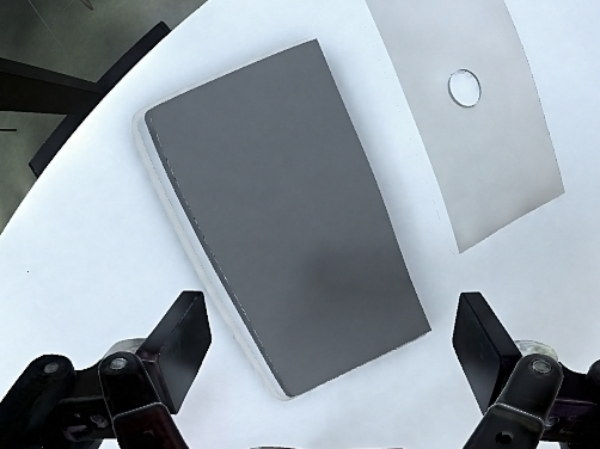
Q: Please work out how wide the dark grey rectangular slab at x=307, y=283 is. Use millimetres.
A: About 99 mm.
Q: Need depth of the dark grey rectangular slab at x=307, y=283 from the camera. Use millimetres.
A: About 177 mm.
